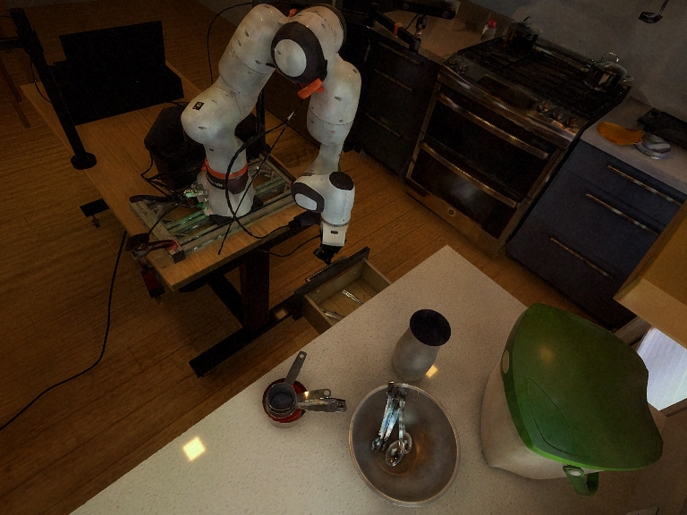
The compost bin near 592,400 and the drawer near 570,270 are 1.69 metres apart.
Between the compost bin near 592,400 and the metal container near 411,359, the one that lies farther from the camera is the metal container.
The oven door near 538,154 and the metal container near 411,359 sit about 1.45 metres from each other.
Looking at the oven door near 538,154 and the drawer near 570,270, the camera sits closer to the oven door.
Straight-line distance, the surface at 521,510 to the surface at 491,274: 1.74 metres.
From the look of it, the surface at 162,37 is 1.46 metres from the camera.
